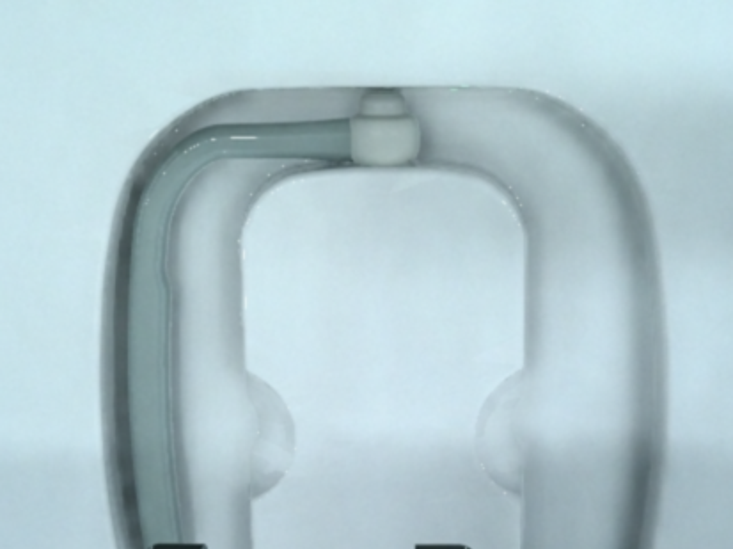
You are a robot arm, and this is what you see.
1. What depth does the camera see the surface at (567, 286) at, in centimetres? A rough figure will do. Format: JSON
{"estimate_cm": 23}
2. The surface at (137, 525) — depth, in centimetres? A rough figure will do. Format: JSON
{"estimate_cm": 25}
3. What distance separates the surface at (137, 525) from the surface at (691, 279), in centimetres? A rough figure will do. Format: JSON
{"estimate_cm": 11}
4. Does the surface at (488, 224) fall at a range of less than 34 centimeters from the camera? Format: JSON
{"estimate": true}
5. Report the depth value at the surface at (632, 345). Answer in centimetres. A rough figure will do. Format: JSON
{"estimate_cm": 23}
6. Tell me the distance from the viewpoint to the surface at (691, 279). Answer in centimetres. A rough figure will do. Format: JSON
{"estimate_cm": 22}
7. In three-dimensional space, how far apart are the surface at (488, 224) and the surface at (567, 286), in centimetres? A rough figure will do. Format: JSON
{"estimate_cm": 2}
